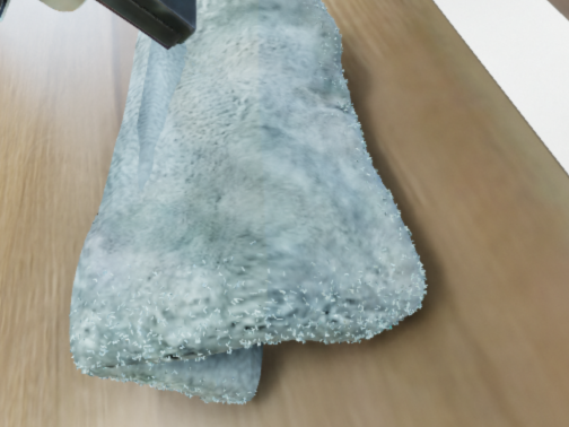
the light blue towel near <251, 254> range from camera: 13.6 centimetres
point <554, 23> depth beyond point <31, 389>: 98.4 centimetres
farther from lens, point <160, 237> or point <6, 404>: Point <6, 404>
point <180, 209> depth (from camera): 15.3 centimetres
